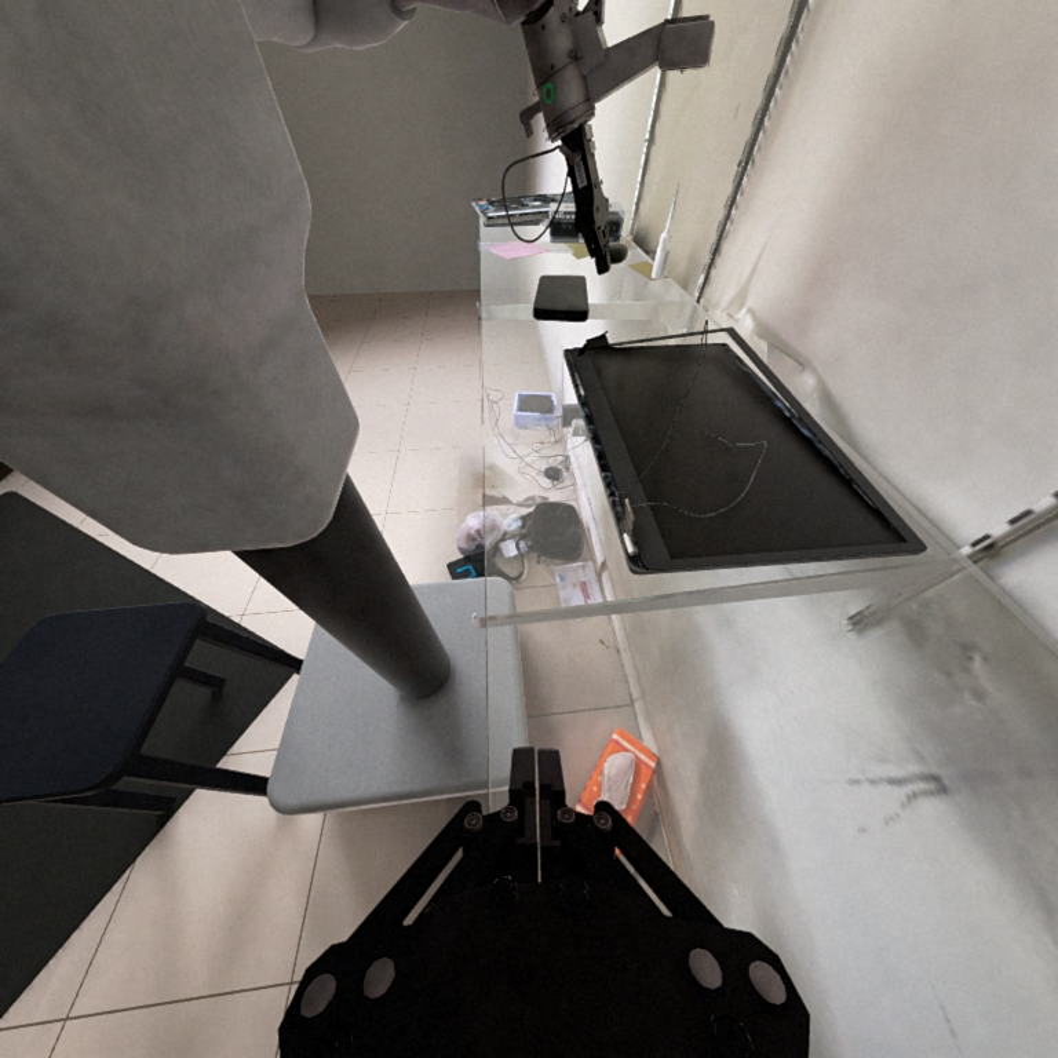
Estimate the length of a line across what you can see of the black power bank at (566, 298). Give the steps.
True size: about 8.1 cm
Edge pixels: (534, 298), (588, 298)
Apparent size = 588 - 534 = 54 px
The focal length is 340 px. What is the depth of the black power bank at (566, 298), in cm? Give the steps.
Depth = focal length * true size / apparent size = 340 * 8.1 / 54 = 51.0 cm
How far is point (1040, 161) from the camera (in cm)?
21.6
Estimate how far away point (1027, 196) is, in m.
0.222
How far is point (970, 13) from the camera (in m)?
0.242
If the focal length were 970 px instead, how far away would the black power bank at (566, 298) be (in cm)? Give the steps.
Depth = focal length * true size / apparent size = 970 * 8.1 / 54 = 145.5 cm
